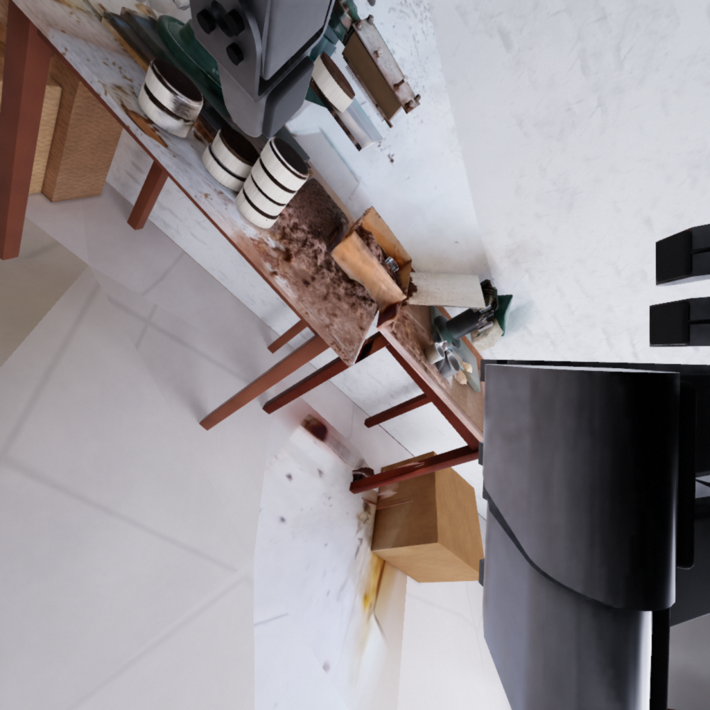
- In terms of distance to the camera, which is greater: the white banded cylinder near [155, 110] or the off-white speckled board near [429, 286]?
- The off-white speckled board.
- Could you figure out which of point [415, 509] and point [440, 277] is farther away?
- Point [415, 509].
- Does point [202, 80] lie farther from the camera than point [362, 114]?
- No.
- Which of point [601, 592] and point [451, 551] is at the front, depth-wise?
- Point [601, 592].
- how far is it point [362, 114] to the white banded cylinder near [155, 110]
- 534 millimetres.
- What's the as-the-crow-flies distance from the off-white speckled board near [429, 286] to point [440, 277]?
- 100 millimetres.
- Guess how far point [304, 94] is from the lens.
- 107 millimetres.
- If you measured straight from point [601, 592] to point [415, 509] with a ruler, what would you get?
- 1620 millimetres.
